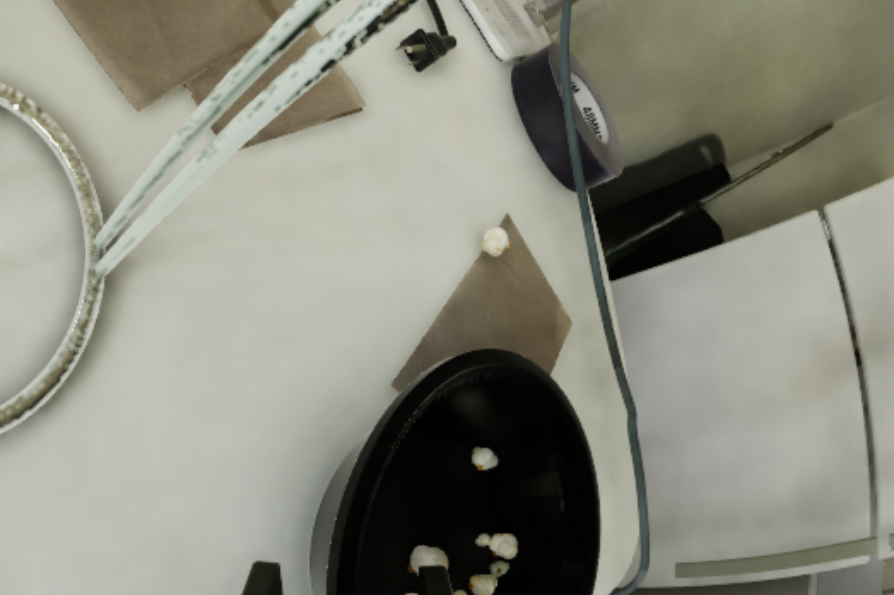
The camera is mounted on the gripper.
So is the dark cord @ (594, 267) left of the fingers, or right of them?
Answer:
right
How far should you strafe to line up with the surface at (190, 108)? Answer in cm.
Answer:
left: 7.6 centimeters
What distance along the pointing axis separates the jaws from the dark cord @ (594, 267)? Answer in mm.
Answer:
277 millimeters
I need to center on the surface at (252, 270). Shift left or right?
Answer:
left
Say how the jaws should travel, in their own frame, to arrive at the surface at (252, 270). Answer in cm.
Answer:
left: 4.5 centimeters, up: 8.2 centimeters, forward: 9.2 centimeters
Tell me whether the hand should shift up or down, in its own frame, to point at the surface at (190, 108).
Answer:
up
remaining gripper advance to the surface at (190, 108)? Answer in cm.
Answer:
9.6 centimeters
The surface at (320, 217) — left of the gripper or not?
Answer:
yep
